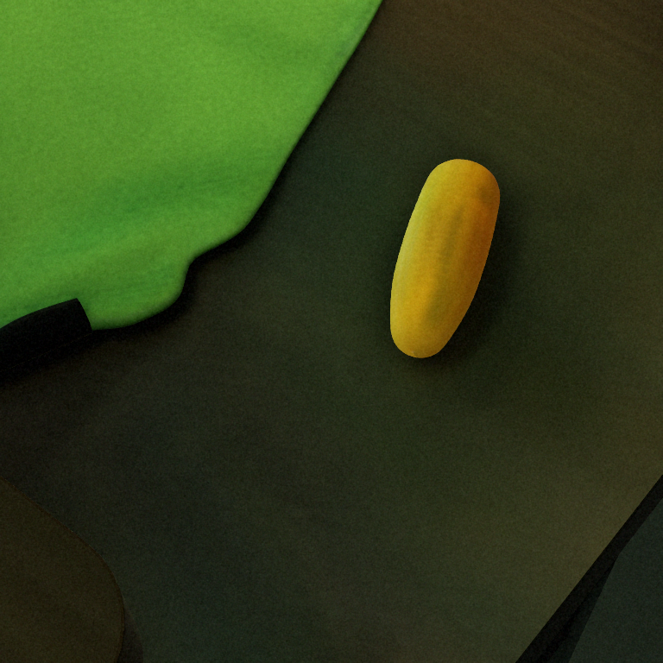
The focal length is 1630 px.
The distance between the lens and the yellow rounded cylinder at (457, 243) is 35.4cm.
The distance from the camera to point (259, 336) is 36.6cm.
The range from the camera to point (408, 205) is 38.3cm.
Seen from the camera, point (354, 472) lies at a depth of 34.6cm.
